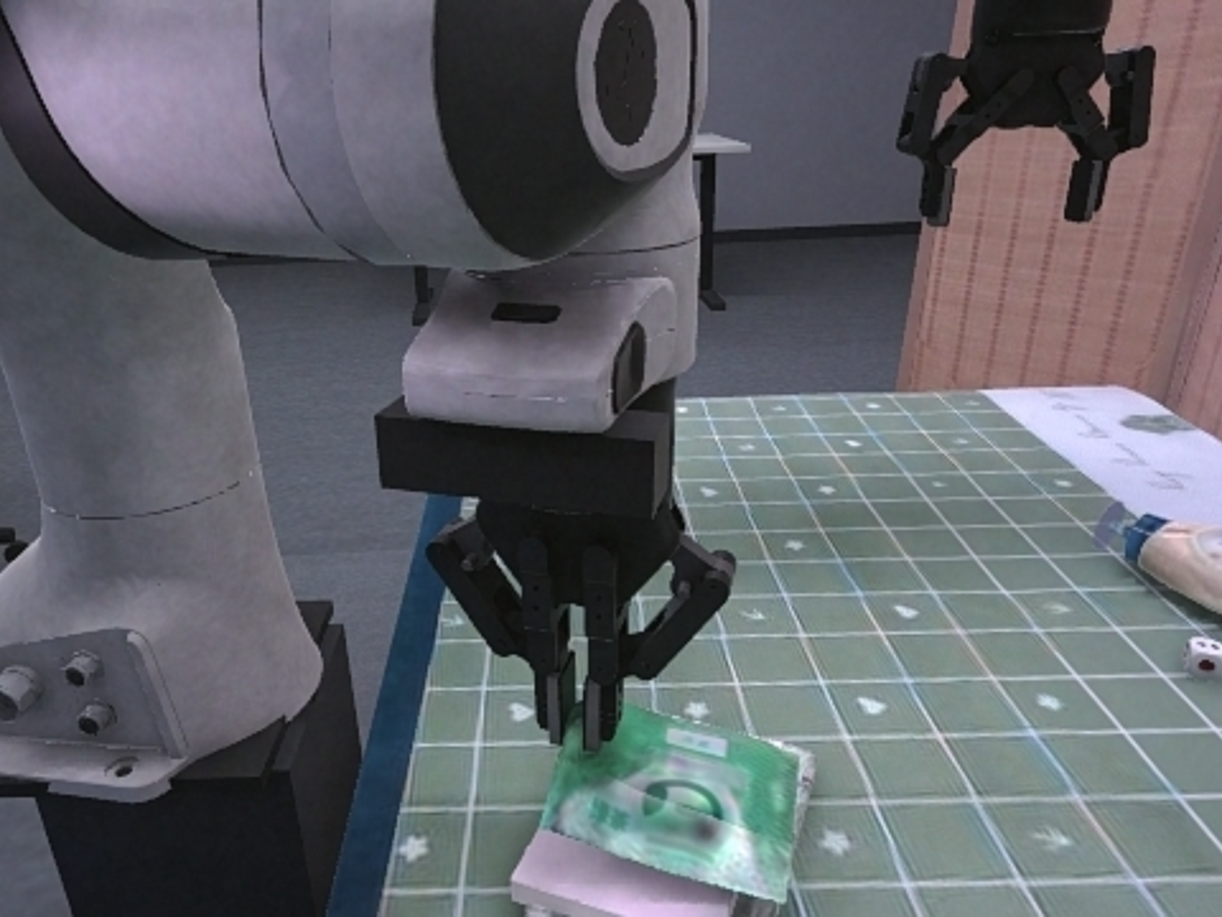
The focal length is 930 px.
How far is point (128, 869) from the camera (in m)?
0.52
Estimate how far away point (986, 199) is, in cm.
145.3
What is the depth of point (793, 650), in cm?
57.0
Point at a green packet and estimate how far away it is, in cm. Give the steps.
Pixel: (645, 801)
Edges: (554, 762), (794, 826)
Span in pixels = √((794 − 554)² + (826 − 762)²) = 248 px
True span ≈ 10.5 cm
Depth = focal length × true span / span in pixels = 930 × 10.5 / 248 = 39.4 cm
